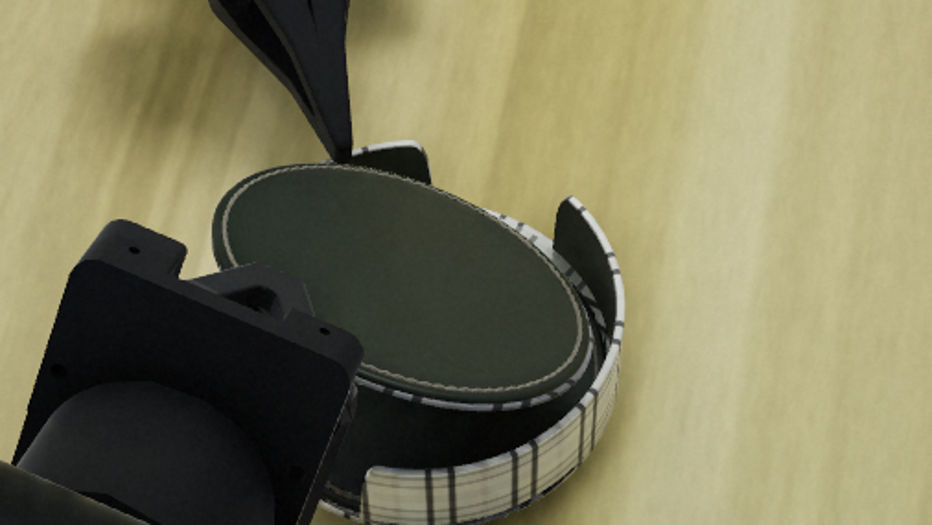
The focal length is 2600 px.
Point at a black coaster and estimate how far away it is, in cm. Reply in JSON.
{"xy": [498, 339], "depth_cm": 67.8}
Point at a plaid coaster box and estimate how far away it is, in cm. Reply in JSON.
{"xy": [411, 485], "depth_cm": 69.9}
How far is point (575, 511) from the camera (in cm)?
72.9
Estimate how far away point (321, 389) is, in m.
0.558
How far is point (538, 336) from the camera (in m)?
0.686
